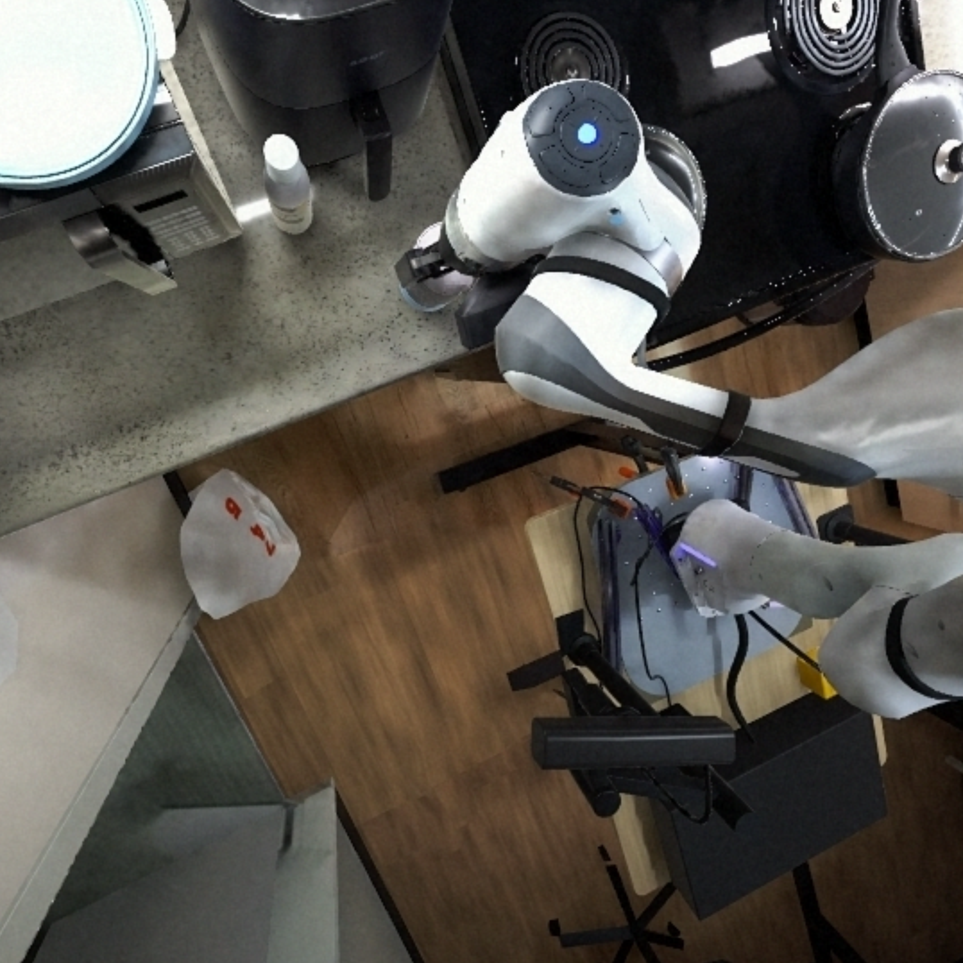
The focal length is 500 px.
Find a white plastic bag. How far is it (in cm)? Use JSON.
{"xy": [233, 521], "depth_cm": 132.8}
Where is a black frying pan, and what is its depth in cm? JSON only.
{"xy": [849, 165], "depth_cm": 76.1}
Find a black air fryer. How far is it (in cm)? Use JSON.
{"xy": [337, 133], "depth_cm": 62.1}
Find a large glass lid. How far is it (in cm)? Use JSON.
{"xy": [942, 124], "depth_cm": 73.5}
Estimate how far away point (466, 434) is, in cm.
171.1
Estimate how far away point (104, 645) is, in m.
0.885
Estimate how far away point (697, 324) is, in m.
0.800
